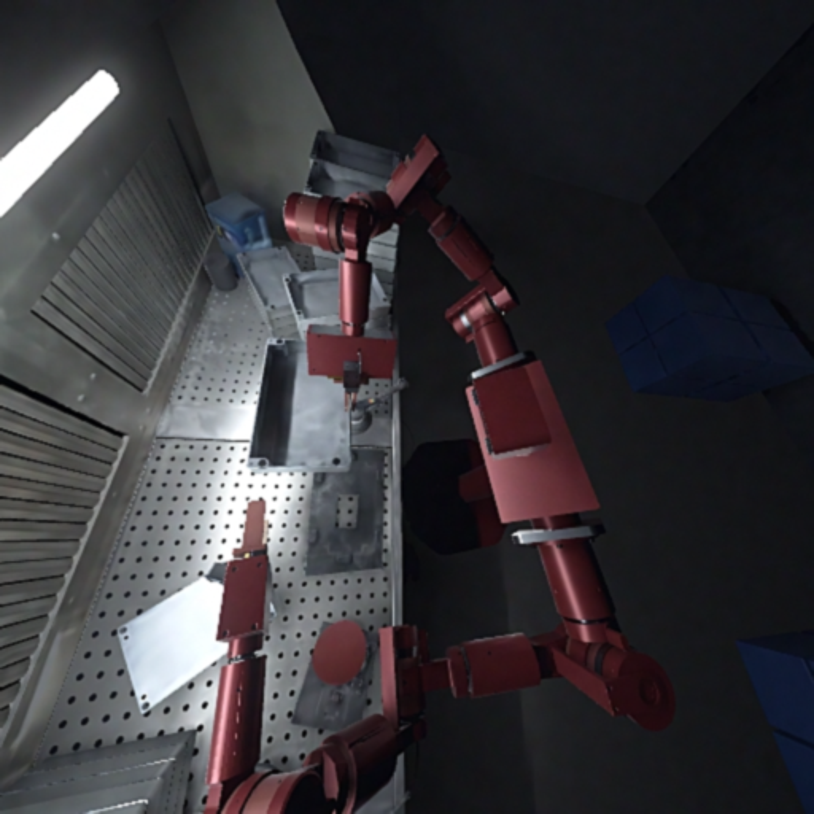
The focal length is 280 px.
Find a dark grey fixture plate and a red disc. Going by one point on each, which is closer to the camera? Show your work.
Dark grey fixture plate: pixel (329, 558), depth ≈ 74.4 cm
Red disc: pixel (336, 652), depth ≈ 65.8 cm
Depths: 65.8 < 74.4
Answer: red disc
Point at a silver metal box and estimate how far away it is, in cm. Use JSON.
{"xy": [321, 431], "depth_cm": 51.8}
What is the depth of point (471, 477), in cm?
118.7
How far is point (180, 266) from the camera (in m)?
0.84
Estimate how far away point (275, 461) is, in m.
0.48
